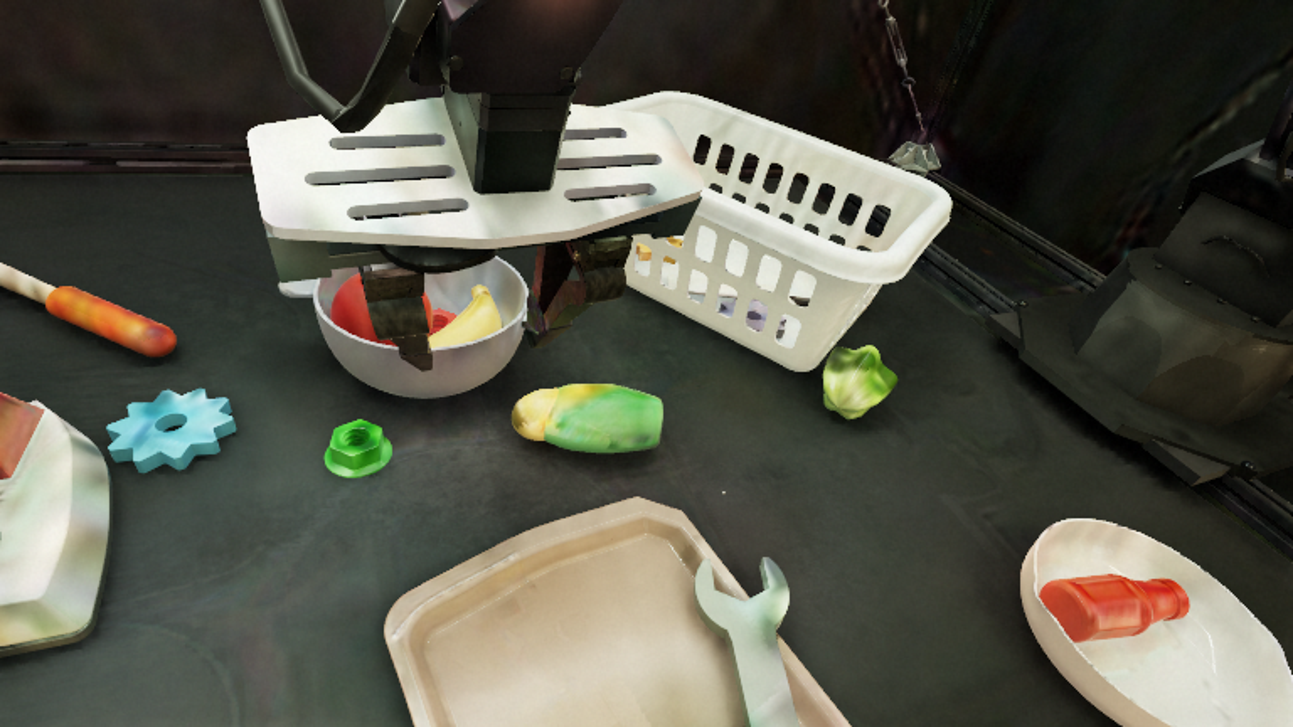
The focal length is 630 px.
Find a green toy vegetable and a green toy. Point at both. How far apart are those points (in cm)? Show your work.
Green toy vegetable: at (571, 414), depth ≈ 34.6 cm
Green toy: at (374, 450), depth ≈ 32.6 cm
Gap in the image plane ≈ 10.1 cm
Depth gap = 34.6 − 32.6 = 2.0 cm
Distance = √(gap in the image plane² + depth gap²) = √(10.1² + 2.0²) = 10.3 cm
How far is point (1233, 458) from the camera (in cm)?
42.3
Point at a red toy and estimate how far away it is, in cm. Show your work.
Pixel: (1090, 618)
Opposite edges: (1111, 574), (1118, 637)
Apparent size = √((1118 − 1111)² + (637 − 574)²) = 63 px
Real size ≈ 3.0 cm
Depth = focal length × real size / apparent size = 630 × 3.0 / 63 = 30.0 cm
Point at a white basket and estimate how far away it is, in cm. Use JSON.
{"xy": [721, 241], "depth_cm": 43.0}
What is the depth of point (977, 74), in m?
0.77
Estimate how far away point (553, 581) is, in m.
0.29
